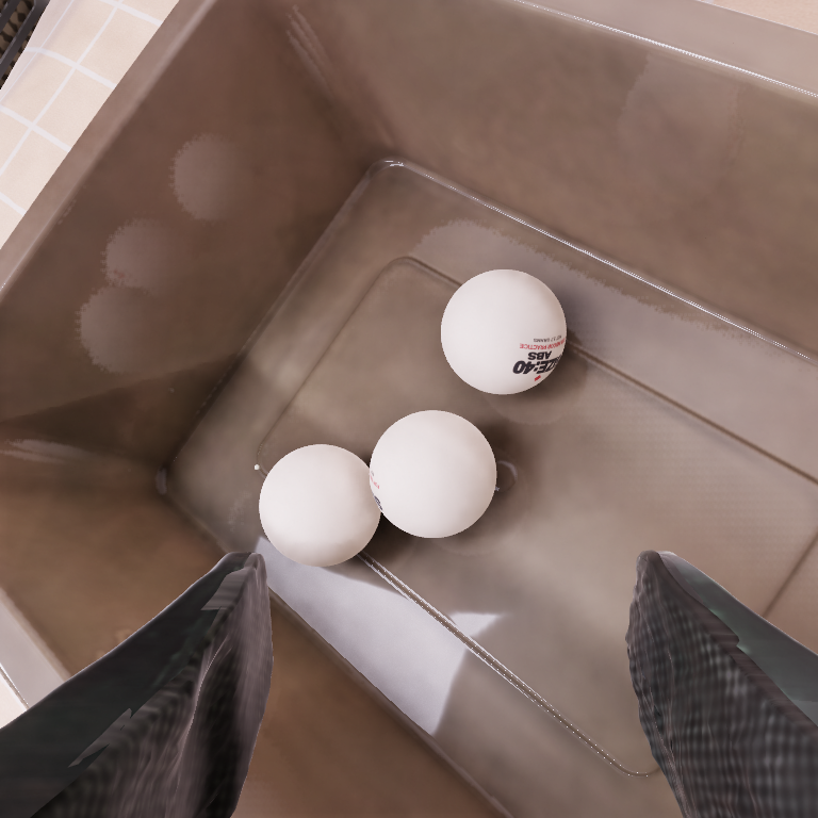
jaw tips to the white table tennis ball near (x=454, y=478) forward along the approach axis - 103 mm
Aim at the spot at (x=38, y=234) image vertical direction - Up
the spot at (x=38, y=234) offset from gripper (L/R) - Left 128 mm
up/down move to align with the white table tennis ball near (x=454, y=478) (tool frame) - Down 27 mm
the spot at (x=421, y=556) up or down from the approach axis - Down
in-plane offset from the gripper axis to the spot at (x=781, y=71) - Right 71 mm, up 81 mm
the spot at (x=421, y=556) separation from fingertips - 141 mm
